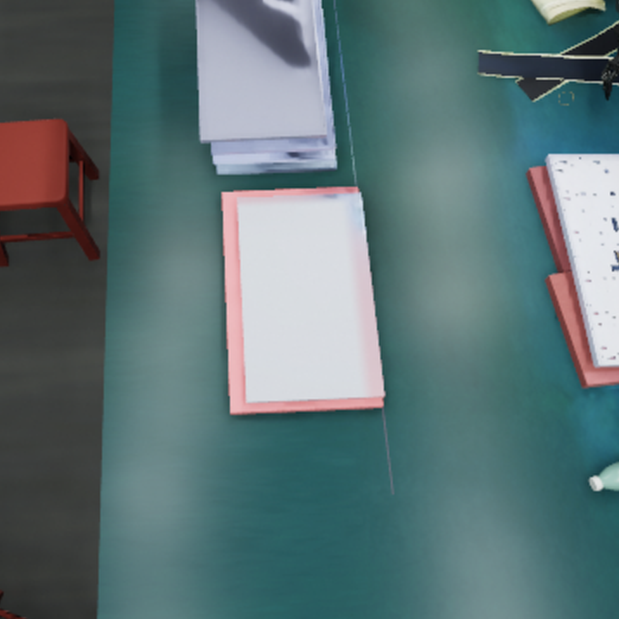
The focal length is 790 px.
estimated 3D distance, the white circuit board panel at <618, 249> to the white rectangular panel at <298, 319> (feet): 3
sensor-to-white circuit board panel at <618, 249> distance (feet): 7
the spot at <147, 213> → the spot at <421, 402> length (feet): 3
